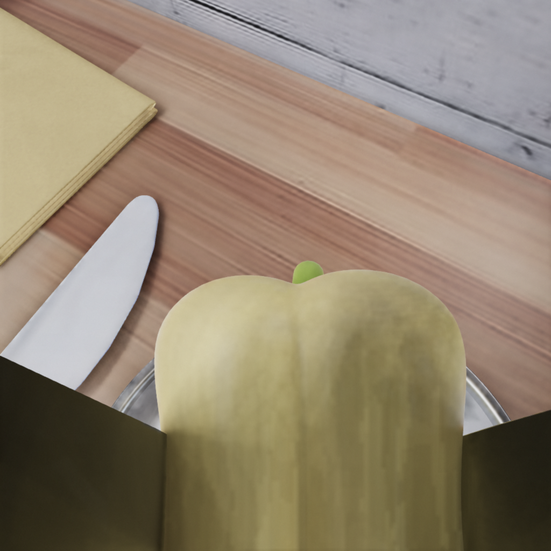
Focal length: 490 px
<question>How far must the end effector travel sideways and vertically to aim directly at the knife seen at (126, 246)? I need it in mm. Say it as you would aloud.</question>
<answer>Left fifty-four millimetres / up twelve millimetres</answer>
